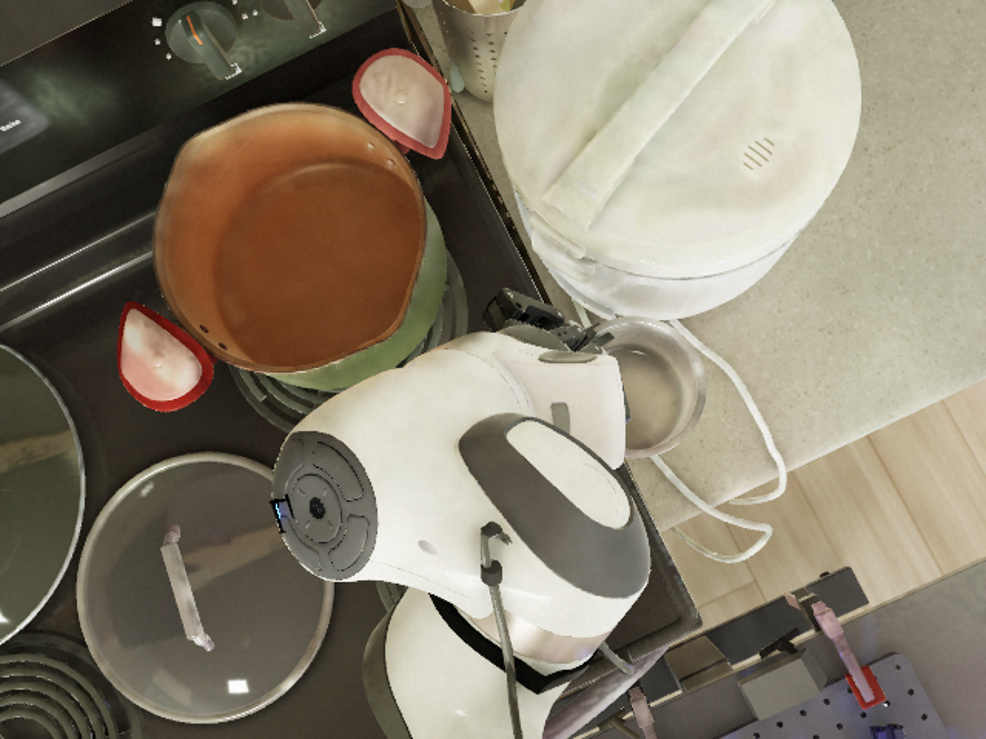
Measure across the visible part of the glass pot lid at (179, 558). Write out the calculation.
True span ≈ 24.1 cm
Edge pixels: (135, 476), (261, 708)
Span in the image = sqrt((261 - 135)^2 + (708 - 476)^2) = 264 px
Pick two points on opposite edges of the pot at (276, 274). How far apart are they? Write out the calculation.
True span ≈ 23.3 cm
Edge pixels: (152, 225), (441, 234)
Span in the image = sqrt((441 - 152)^2 + (234 - 225)^2) = 289 px
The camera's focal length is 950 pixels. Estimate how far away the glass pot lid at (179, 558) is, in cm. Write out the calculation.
Distance from the camera = focal length * true span / span in the image = 950 * 24.1 / 264 = 86.7 cm
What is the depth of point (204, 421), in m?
0.892
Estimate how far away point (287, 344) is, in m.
0.870
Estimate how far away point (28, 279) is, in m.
0.888
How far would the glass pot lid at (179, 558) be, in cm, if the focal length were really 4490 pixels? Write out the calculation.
Distance from the camera = focal length * true span / span in the image = 4490 * 24.1 / 264 = 409.9 cm
